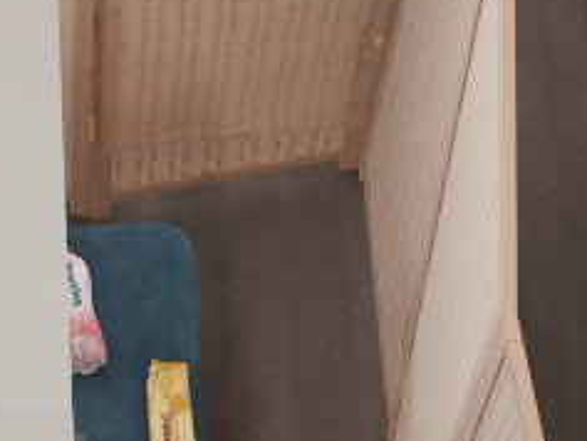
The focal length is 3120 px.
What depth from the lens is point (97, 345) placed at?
4.479 metres

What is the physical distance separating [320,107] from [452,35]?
0.920m

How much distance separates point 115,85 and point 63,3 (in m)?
0.267

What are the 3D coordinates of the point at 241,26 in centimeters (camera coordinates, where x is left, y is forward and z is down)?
(8.2, 491.0, -30.6)

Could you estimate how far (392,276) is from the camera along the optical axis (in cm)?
512.8

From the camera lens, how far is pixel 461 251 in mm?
4013

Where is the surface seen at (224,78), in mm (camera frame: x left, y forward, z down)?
(112, 5059, -231)

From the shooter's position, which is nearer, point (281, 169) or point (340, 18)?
point (340, 18)

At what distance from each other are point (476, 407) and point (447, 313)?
1.500ft

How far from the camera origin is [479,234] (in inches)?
150.20

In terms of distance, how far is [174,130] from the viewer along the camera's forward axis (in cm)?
518.7

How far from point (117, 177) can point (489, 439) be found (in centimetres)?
173.0

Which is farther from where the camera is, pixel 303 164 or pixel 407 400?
pixel 303 164

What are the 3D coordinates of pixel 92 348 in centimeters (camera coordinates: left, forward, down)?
(28.8, 447.1, 18.3)

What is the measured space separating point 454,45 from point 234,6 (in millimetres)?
622

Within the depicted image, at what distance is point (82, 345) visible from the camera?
4468 mm

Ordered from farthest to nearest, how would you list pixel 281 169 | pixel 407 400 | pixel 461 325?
pixel 281 169
pixel 407 400
pixel 461 325

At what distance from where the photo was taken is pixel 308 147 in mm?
5381

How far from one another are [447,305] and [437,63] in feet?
1.639

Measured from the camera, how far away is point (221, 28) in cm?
490.2

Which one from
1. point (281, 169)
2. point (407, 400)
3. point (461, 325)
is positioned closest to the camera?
point (461, 325)

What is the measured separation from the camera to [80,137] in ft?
16.864
